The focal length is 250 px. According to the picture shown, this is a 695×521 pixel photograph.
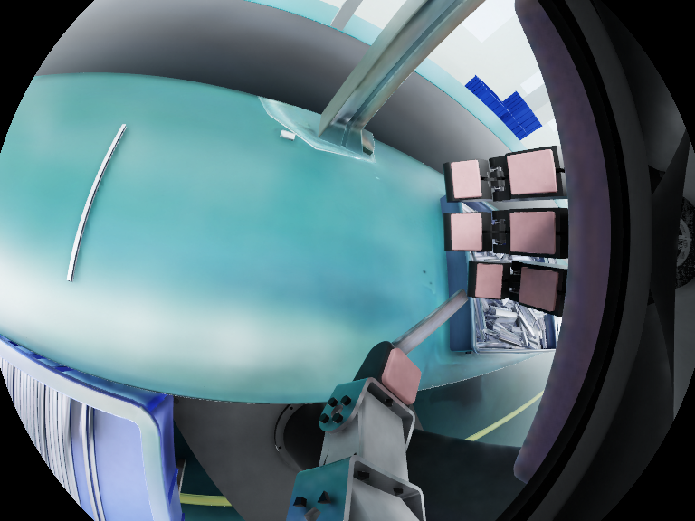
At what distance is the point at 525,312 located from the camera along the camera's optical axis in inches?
15.02

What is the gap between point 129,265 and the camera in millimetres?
160

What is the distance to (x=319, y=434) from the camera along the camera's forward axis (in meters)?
0.325

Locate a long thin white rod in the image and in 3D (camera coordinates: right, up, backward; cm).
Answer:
[71,263], at (-24.0, -0.3, -12.3)

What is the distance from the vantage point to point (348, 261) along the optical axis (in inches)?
10.75

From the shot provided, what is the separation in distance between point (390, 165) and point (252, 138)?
21.1 centimetres

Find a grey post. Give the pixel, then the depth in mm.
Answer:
(385, 70), 212 mm

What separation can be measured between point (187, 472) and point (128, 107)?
1035mm

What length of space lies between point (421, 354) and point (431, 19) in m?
0.366

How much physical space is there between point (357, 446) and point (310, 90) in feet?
1.475

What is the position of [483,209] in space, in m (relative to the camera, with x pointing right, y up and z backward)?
(0.256, 0.096, -0.417)

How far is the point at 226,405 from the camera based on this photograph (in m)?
0.398

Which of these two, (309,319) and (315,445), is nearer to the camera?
(309,319)

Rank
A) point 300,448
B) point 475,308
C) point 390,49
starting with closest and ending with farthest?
point 390,49, point 475,308, point 300,448

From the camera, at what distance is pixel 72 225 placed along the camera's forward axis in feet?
0.433

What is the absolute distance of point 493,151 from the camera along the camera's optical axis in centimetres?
73.7

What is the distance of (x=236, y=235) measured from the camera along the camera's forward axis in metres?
0.220

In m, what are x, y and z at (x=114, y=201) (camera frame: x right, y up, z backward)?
(-0.224, 0.057, -0.162)
